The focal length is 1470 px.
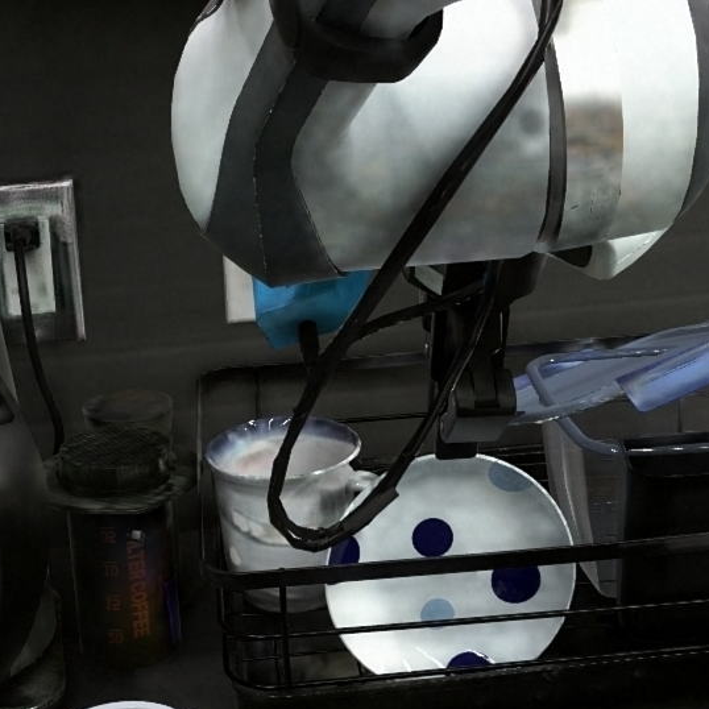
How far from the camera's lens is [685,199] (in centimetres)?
47.6

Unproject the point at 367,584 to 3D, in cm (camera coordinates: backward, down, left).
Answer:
(-81.5, 12.7, -0.7)

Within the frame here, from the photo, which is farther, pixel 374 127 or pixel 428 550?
pixel 428 550

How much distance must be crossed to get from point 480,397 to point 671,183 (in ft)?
0.651

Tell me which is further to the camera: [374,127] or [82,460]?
[82,460]

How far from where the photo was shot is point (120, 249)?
1.001m

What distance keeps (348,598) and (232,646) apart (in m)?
0.081

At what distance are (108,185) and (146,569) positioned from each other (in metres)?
0.265

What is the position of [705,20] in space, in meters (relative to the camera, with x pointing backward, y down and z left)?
(-0.465, -0.106, -0.112)

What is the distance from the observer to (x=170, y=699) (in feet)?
2.866

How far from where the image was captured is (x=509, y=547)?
82.1 cm

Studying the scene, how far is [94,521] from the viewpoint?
87.1cm

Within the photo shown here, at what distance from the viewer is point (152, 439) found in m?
0.892

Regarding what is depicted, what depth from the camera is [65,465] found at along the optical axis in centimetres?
86.9

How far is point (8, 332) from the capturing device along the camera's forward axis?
39.22 inches

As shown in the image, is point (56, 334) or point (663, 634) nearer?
point (663, 634)

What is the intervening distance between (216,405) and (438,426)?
357 mm
